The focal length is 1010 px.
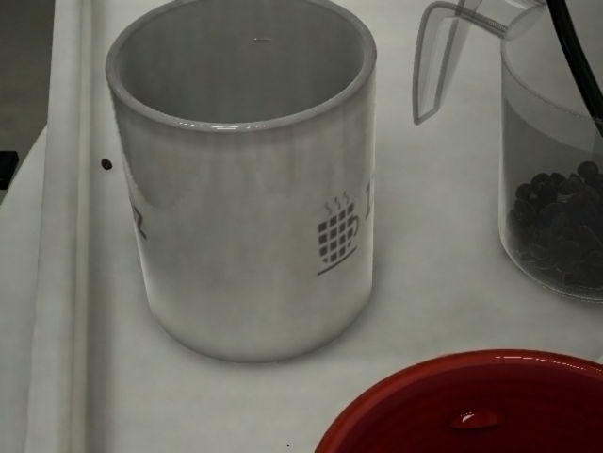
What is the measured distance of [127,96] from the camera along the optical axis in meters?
0.288

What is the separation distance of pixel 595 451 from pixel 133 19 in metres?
0.355

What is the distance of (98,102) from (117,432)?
0.185m

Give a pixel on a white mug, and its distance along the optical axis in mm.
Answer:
(251, 248), 303 mm

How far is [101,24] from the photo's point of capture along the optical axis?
0.509m

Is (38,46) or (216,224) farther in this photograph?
(38,46)

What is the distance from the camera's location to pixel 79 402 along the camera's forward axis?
12.20 inches

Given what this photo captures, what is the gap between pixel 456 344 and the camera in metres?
0.341

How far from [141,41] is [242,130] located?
0.223 ft

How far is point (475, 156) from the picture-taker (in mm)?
420

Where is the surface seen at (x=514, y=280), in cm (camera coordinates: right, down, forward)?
(7.6, 1.9, 36.3)

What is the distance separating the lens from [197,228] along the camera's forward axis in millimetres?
301

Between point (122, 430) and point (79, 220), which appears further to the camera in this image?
point (79, 220)

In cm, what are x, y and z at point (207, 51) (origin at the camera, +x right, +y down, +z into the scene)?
(-3.2, -5.9, 34.4)

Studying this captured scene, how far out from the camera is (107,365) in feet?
1.109

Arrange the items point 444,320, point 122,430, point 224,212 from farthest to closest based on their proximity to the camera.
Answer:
point 444,320
point 122,430
point 224,212

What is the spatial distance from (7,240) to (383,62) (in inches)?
7.55

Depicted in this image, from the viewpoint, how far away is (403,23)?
50.4 cm
